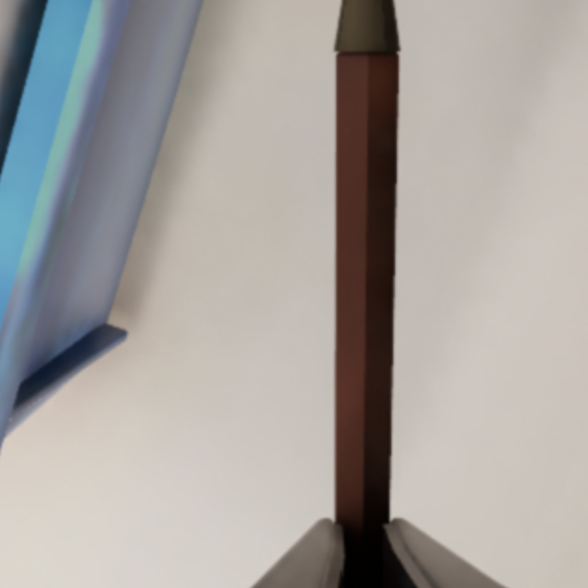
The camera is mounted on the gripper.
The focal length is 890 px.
**Which is nearer in depth, point [50, 381] or point [361, 412]?**
Point [361, 412]

**Between the pencil seen at [370, 243] and point [146, 169], how much farther out is the latter?**
~0.118 meters

**the depth at point [67, 182]?**
~0.138 meters

